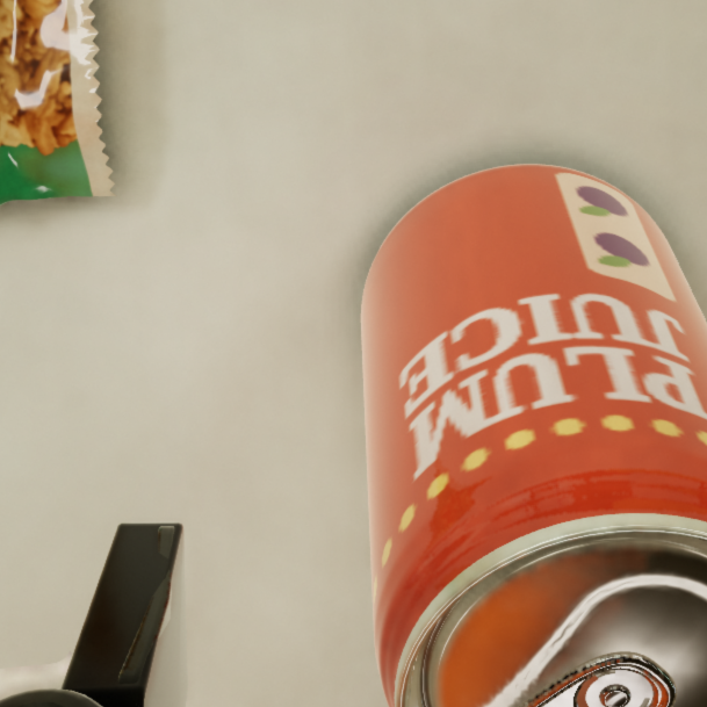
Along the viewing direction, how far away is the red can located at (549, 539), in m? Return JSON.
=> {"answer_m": 0.159}
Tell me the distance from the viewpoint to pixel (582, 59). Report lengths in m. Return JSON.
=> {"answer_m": 0.239}
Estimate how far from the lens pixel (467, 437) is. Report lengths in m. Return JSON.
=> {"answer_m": 0.179}
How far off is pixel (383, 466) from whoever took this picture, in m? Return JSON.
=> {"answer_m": 0.196}
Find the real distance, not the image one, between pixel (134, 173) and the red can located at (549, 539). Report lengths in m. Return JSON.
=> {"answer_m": 0.119}
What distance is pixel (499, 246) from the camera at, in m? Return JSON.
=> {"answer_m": 0.216}
